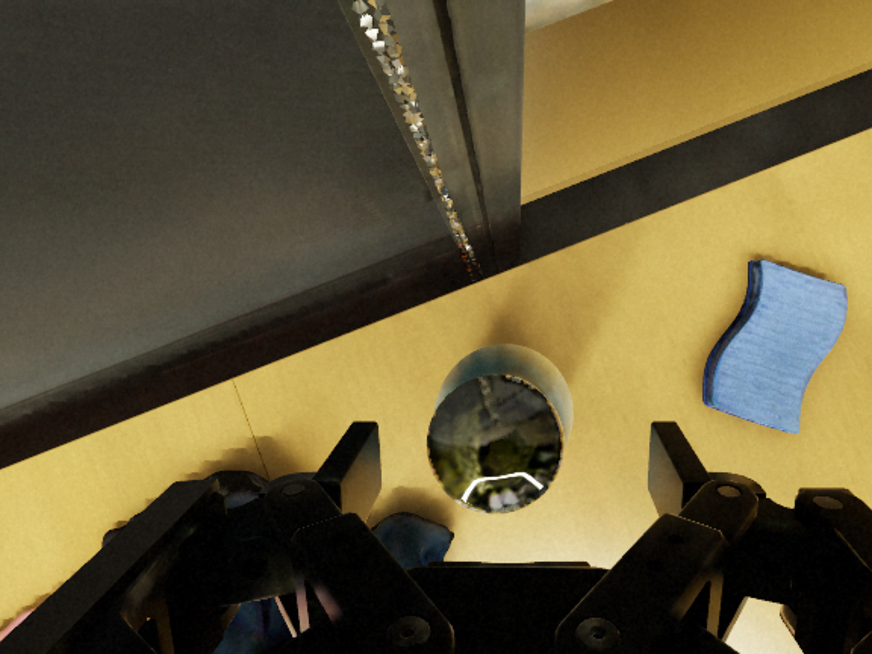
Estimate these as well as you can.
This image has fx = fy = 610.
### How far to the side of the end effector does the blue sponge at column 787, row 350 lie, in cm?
right by 18.4 cm

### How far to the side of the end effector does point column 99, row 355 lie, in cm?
left by 30.5 cm

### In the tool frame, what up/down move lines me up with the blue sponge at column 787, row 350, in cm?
down by 3.7 cm

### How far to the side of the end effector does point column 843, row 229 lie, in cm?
right by 23.8 cm

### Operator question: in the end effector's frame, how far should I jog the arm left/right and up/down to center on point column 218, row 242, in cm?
left by 15.9 cm, up by 4.4 cm

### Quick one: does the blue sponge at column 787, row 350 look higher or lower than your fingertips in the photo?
higher

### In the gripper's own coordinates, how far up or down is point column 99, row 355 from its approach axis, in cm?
down by 4.8 cm

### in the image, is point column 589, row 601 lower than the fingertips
yes

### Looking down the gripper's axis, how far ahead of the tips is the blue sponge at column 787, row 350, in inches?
approx. 8.9 in

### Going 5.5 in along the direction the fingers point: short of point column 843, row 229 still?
yes

